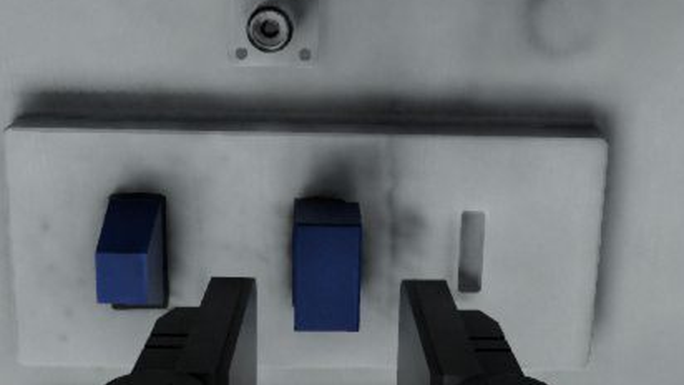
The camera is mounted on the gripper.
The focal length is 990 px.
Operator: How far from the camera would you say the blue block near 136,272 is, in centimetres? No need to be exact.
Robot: 18
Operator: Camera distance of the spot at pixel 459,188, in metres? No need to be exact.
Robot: 0.19
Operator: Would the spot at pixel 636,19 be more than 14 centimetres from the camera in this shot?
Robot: yep
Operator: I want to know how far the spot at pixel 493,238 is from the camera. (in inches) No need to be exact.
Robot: 8
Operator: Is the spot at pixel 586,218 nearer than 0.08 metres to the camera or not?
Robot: nope
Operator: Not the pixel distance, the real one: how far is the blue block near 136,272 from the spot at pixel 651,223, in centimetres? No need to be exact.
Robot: 10
